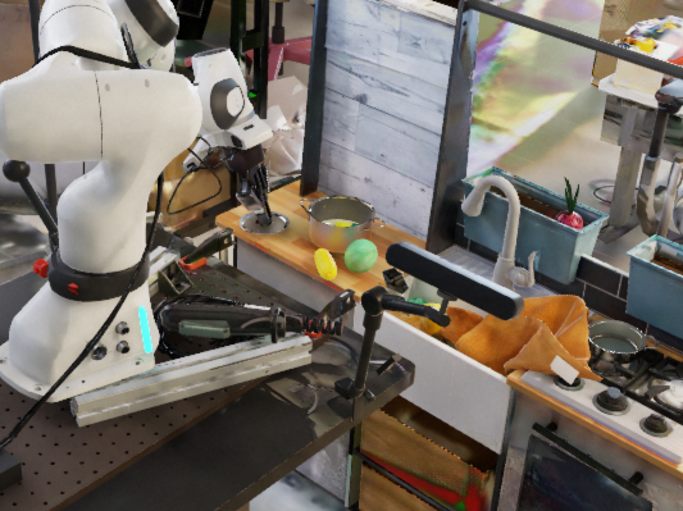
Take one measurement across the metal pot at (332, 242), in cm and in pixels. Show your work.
Actual size ≈ 13.5 cm
Opposite edges: (310, 227), (379, 218)
Apparent size = √((379 - 310)² + (227 - 218)²) = 70 px
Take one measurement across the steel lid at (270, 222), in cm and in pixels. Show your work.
Actual size ≈ 9.8 cm
Opposite edges: (239, 222), (289, 222)
Apparent size = 289 - 239 = 50 px
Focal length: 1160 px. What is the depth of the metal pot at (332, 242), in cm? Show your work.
Depth = focal length × actual size / apparent size = 1160 × 13.5 / 70 = 223.7 cm
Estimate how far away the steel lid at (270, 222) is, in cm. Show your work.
Depth = focal length × actual size / apparent size = 1160 × 9.8 / 50 = 227.4 cm
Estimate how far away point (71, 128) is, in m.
1.373
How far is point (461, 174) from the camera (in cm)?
221.3
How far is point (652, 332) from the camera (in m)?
2.036
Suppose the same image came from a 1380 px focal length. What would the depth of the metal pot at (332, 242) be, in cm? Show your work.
Depth = focal length × actual size / apparent size = 1380 × 13.5 / 70 = 266.1 cm
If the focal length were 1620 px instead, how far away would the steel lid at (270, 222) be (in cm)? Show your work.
Depth = focal length × actual size / apparent size = 1620 × 9.8 / 50 = 317.5 cm
